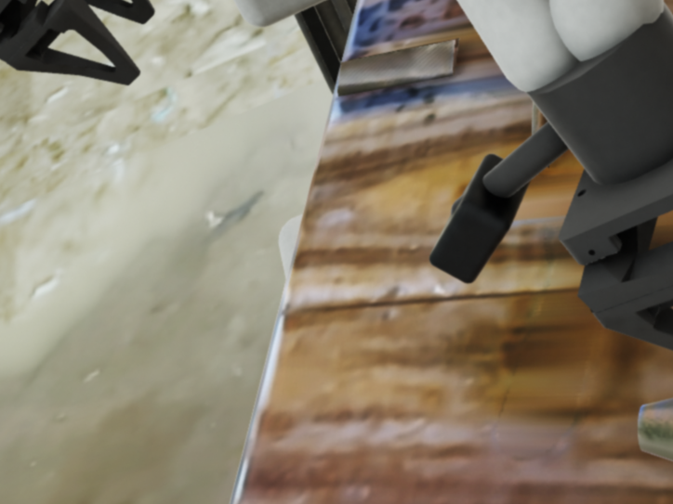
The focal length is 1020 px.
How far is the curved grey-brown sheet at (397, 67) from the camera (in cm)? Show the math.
Physical size: about 8.9 cm
Endpoints: (338, 79), (457, 56)
Size in pixels = sqrt((457 - 338)^2 + (79 - 56)^2) = 121 px
Distance from the camera = focal length * physical size / size in pixels = 1020 * 8.9 / 121 = 75.0 cm
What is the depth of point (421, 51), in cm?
74.4
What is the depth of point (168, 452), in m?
1.615
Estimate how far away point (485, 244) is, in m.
0.432
